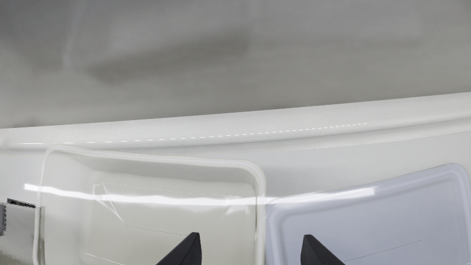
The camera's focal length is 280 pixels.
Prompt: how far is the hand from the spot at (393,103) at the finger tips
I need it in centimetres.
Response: approximately 12.2 cm

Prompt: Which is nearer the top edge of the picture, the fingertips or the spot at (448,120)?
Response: the spot at (448,120)

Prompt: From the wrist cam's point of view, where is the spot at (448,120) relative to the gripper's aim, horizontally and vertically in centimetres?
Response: right by 13.4 cm; up by 2.5 cm

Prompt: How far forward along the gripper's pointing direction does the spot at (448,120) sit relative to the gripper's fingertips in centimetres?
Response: approximately 6.7 cm

